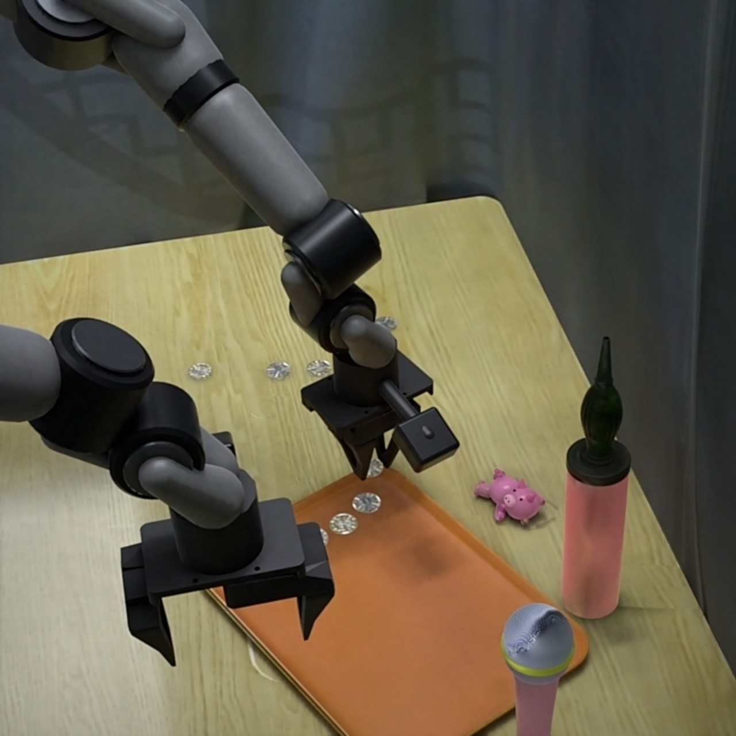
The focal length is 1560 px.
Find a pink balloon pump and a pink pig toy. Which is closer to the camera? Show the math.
Pink balloon pump: at (602, 517), depth ≈ 123.2 cm
Pink pig toy: at (513, 499), depth ≈ 138.5 cm
Compare the depths: 123.2 < 138.5
Answer: pink balloon pump
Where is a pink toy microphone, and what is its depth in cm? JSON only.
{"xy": [537, 663], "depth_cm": 106.9}
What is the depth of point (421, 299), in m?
1.672
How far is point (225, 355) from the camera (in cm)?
161.0
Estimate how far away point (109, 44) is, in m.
1.242
